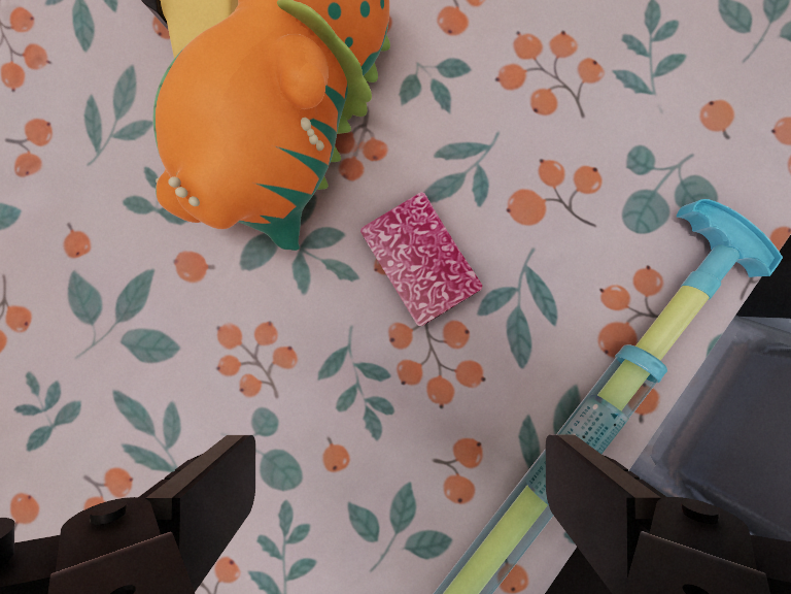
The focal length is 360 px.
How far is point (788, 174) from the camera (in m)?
0.272
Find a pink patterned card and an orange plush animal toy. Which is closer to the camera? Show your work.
Pink patterned card: pixel (413, 257), depth ≈ 27.6 cm
Orange plush animal toy: pixel (220, 95), depth ≈ 18.5 cm
Comparison: 18.5 < 27.6
Closer: orange plush animal toy
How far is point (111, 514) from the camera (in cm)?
6.0
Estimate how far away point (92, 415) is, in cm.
29.2
